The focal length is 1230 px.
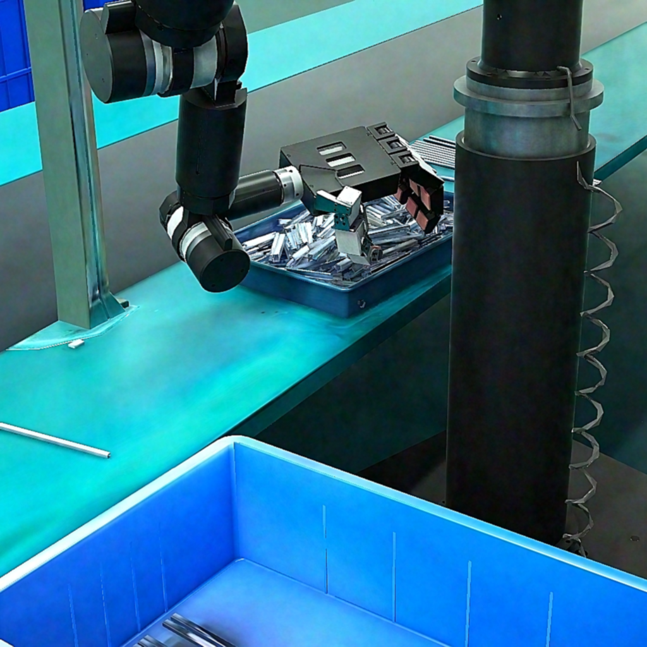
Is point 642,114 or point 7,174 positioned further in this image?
point 642,114

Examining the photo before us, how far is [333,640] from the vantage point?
127.6cm

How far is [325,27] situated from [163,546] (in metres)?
2.33

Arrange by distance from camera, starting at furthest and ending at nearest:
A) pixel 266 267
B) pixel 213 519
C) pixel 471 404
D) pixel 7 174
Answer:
pixel 7 174 → pixel 266 267 → pixel 471 404 → pixel 213 519

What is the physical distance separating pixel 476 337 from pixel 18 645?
26.70 inches

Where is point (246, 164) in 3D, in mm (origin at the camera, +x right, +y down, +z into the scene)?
(-142, -294, 2276)

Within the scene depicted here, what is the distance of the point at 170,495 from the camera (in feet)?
4.18

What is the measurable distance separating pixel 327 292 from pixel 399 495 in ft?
1.53

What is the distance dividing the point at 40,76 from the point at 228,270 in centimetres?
33.2

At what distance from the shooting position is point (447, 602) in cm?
124.4

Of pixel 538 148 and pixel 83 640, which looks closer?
pixel 83 640

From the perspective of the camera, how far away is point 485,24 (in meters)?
1.42

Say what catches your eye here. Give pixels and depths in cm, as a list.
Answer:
- grey post [81, 215]: 156.1 cm
- long thin white rod [42, 436]: 136.6 cm
- silver rail [197, 639]: 127.5 cm
- dark blue tray [301, 292]: 167.9 cm

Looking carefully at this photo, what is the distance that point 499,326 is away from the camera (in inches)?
59.58

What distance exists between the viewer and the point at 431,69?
291.6cm

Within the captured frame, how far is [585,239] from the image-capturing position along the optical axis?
1.50 metres

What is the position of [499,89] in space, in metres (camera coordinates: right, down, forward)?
(0.201, -0.268, 1.405)

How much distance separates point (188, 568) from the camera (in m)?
1.34
